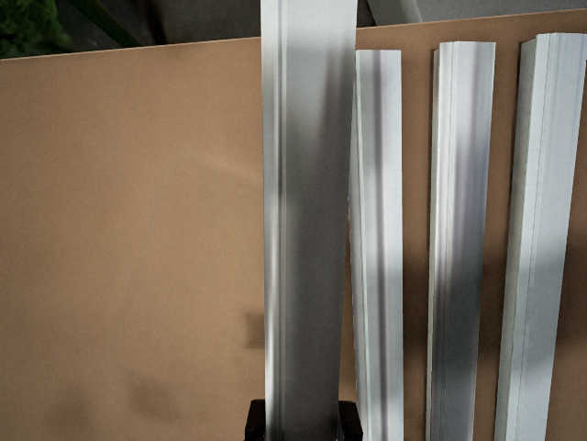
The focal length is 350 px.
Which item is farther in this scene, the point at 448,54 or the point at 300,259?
the point at 448,54

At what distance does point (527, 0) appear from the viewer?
606 mm

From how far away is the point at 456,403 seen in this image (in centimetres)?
21.6

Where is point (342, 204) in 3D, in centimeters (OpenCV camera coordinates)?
(1.8, -0.6, 12.9)

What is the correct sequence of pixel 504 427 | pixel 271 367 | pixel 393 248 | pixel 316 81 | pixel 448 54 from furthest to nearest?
pixel 504 427, pixel 393 248, pixel 448 54, pixel 271 367, pixel 316 81

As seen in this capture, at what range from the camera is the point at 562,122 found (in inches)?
6.96

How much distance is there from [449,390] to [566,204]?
127 mm

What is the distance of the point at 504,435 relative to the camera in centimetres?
22.7

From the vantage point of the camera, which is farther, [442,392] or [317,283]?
[442,392]

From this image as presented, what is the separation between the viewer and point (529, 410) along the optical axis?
0.21 m

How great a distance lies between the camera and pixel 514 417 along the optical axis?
21.4cm

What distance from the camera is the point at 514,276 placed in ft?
0.67

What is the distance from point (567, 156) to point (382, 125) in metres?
0.10

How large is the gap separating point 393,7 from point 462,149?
61.4 cm

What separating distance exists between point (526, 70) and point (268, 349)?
0.19 meters

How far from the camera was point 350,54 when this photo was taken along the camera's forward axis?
0.12m

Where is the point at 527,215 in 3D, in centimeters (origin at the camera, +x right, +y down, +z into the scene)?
(12.5, -0.3, 18.4)
